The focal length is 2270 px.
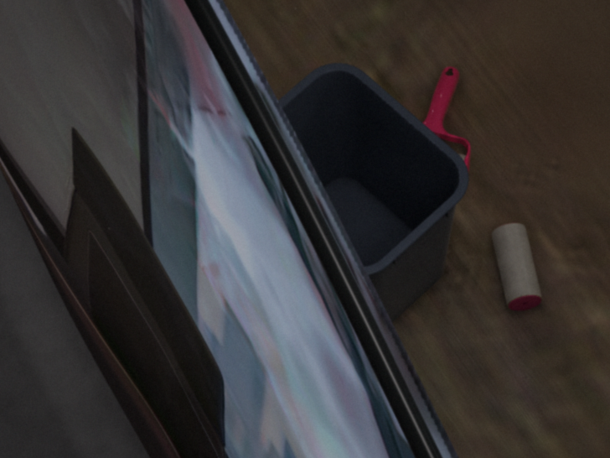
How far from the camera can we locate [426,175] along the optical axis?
2672 mm

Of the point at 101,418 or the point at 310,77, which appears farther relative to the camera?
the point at 101,418

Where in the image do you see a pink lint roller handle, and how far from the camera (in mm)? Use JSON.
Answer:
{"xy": [436, 122], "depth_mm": 2833}

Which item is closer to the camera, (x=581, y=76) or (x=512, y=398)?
(x=512, y=398)

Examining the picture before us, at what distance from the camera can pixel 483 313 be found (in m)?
2.764

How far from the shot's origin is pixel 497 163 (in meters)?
2.854

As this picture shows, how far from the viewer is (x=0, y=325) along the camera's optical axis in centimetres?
360.4

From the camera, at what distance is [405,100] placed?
2900mm

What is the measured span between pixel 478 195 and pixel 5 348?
1046 millimetres

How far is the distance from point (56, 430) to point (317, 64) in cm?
88.7

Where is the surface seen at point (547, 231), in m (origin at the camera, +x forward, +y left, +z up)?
(2.808, -0.301, -0.004)

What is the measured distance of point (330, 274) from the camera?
1519mm

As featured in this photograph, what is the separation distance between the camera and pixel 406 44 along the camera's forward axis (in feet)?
9.632

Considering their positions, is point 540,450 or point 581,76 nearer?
point 540,450

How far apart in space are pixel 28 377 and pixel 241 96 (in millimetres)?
2026

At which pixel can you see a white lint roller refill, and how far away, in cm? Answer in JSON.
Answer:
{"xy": [520, 271], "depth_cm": 273.9}

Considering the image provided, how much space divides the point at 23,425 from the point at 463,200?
39.45 inches

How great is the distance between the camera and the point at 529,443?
2.688 metres

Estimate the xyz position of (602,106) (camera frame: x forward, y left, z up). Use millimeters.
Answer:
(2881, -379, 155)
